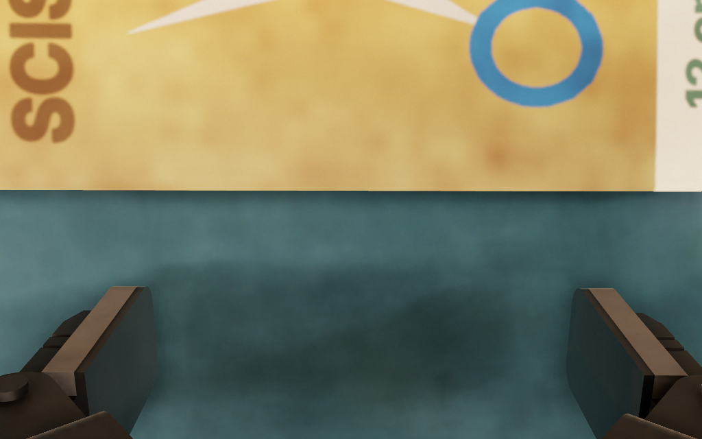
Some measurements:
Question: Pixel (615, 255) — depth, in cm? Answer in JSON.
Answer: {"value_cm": 16.7}

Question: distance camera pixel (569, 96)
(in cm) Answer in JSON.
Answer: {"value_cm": 14.5}

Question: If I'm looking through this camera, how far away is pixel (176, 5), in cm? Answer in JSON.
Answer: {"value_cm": 14.0}

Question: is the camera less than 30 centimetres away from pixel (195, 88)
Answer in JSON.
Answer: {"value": true}

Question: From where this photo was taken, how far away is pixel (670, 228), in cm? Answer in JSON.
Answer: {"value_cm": 16.8}

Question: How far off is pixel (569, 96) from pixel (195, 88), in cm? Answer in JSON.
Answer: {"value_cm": 7.3}

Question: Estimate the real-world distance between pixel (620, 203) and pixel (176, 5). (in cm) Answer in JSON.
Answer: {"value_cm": 10.5}

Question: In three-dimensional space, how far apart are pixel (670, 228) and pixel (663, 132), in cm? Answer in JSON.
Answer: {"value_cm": 3.1}

